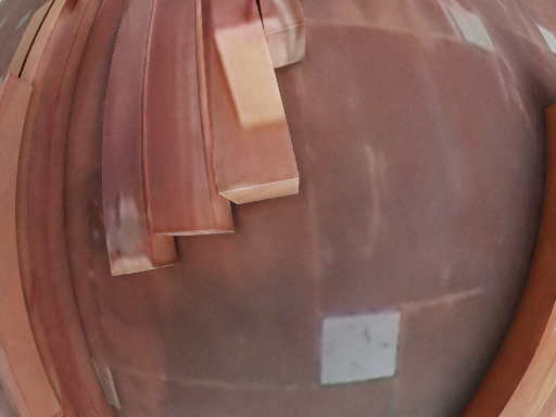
Work out how much farther the reddish-brown plank near (62, 66) lies from the camera than pixel (201, 188) does. Answer in centimeters. A rough figure will do. Digits only. -> 6
Camera distance of the long wooden block near (236, 123)? Answer in centimeters. A rough figure will do. Digits only. -> 16
Pixel (137, 10) vs pixel (20, 315): how much deeper into the scene is the first? Answer in centimeters. A rough figure will do. Digits only. -> 6
How distant is the long wooden block near (236, 123) from pixel (20, 315)? Answer in centimeters. A rough figure will do. Digits only. -> 29
depth of pixel (533, 276)
Answer in centimeters. A rough figure will do. Digits only. -> 17
What depth does the camera see pixel (26, 227) at? Answer in centimeters. A rough figure will do. Digits only. -> 19
